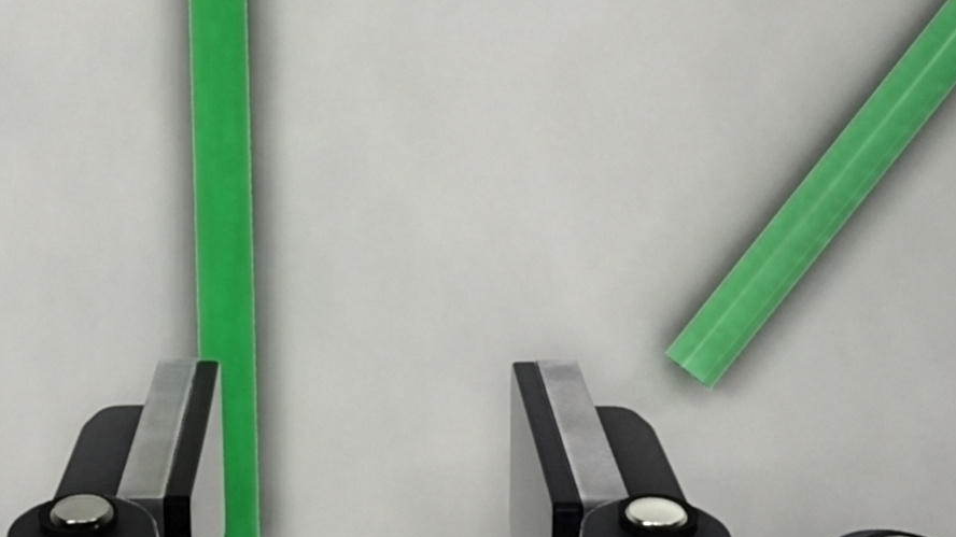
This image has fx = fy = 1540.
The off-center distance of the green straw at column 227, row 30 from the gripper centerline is 2 centimetres to the left.
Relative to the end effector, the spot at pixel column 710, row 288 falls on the right.
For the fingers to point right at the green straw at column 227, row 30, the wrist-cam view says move up.
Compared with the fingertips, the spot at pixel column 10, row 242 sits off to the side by 5 centimetres to the left.
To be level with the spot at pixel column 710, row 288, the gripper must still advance 5 centimetres.
